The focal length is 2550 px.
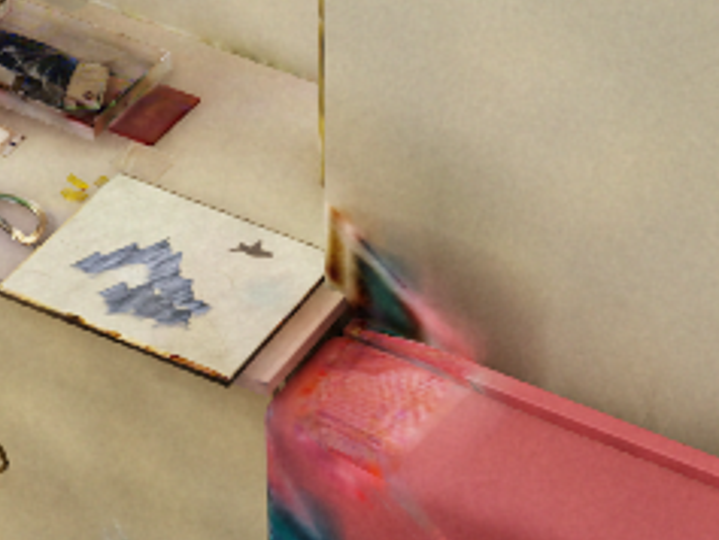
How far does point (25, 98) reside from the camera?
2.62m

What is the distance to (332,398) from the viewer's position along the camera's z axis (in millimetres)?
2358

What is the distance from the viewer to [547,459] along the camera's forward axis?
7.524 ft

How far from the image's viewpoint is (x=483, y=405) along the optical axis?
2.35 meters

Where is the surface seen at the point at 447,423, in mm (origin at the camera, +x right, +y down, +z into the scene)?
(80, 140, 2330)

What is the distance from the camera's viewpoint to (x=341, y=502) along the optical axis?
7.736 feet

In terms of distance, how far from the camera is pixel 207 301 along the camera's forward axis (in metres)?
2.41

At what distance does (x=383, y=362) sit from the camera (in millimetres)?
2391

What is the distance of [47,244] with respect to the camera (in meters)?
2.47

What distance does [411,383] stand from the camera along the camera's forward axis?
2.37 metres

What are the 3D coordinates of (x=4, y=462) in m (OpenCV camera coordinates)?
(-0.360, 0.197, 2.626)

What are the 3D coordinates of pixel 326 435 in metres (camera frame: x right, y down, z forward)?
(-0.030, 0.151, 2.333)
